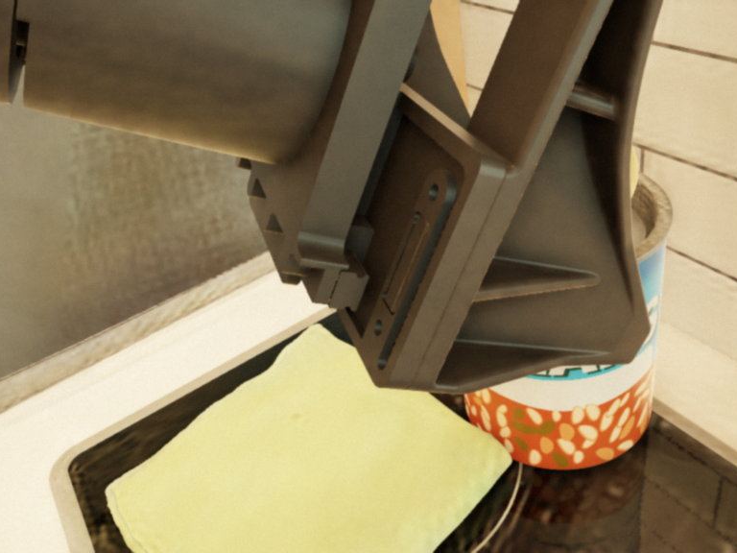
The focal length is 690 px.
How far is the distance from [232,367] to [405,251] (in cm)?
18.2

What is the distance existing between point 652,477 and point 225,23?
186 mm

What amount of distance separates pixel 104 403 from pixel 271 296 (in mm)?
92

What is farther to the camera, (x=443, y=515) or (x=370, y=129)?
(x=443, y=515)

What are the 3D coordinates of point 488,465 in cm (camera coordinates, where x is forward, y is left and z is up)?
(22.0, -3.8, -6.0)

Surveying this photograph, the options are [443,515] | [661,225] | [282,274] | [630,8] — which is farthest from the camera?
[443,515]

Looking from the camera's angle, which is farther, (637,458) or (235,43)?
(637,458)

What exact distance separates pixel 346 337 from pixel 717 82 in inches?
6.61

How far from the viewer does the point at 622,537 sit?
206 mm

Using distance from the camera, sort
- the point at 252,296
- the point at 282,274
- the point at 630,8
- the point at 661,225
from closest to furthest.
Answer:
the point at 630,8 → the point at 282,274 → the point at 661,225 → the point at 252,296

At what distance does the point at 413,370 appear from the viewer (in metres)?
0.132

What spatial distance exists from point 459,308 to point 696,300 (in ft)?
0.555

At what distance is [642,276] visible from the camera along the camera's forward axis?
0.187m

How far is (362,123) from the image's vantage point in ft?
0.430

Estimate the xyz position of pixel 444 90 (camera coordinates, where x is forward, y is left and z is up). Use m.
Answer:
(0.217, -0.024, 0.058)

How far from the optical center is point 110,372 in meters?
0.315

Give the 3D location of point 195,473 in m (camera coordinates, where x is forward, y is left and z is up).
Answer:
(0.243, 0.062, -0.070)

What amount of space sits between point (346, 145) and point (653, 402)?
0.167 meters

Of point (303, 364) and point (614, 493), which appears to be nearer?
point (614, 493)

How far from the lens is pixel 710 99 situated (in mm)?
217

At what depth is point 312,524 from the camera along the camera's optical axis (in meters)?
0.214

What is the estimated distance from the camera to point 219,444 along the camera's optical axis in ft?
0.820

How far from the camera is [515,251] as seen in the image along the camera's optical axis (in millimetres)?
149
